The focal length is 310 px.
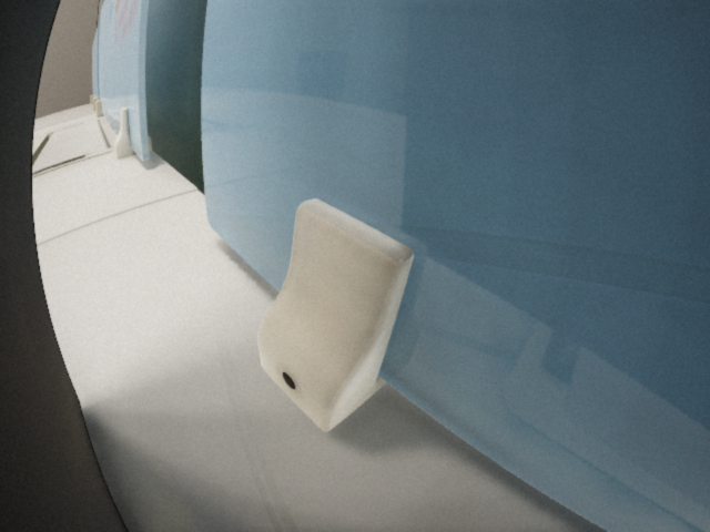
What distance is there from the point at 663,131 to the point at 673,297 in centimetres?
2.3

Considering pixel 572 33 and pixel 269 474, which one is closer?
pixel 572 33

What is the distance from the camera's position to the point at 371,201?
0.207ft

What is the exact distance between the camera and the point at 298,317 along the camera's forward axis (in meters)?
0.076

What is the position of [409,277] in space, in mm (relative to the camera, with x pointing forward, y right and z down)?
(63, 11, 2)

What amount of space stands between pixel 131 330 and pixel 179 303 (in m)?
0.023

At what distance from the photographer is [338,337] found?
7.0 cm

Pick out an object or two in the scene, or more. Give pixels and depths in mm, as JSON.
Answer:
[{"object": "blue divider", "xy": [129, 27], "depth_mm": 177}]

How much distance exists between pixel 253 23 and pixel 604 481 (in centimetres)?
14.7

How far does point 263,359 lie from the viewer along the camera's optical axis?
3.39 inches

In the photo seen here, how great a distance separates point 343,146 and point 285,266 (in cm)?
4.6

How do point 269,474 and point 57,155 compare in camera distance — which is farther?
point 57,155

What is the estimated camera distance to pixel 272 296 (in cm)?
11.9

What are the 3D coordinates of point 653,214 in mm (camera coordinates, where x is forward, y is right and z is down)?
(28, 40, -7)

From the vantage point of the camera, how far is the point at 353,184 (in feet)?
0.213

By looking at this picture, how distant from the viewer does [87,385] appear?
6.9cm

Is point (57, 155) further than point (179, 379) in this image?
Yes

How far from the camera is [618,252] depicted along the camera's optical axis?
0.033 metres
